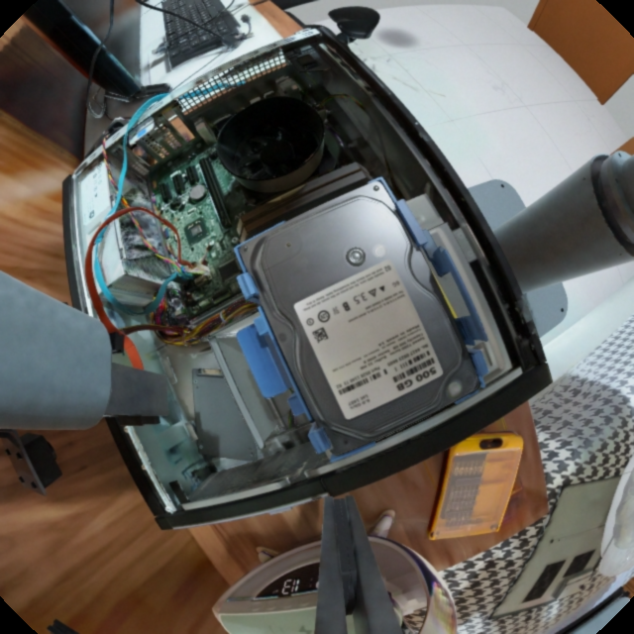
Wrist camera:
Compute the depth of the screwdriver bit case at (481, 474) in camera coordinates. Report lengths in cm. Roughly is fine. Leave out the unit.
24
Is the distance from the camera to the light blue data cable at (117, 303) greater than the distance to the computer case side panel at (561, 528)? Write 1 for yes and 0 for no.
0
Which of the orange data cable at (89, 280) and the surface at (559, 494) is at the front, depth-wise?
orange data cable at (89, 280)
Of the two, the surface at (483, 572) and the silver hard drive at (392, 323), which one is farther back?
surface at (483, 572)
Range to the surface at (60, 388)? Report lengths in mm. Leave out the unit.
60
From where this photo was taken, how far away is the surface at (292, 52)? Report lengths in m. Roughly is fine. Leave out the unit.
0.23
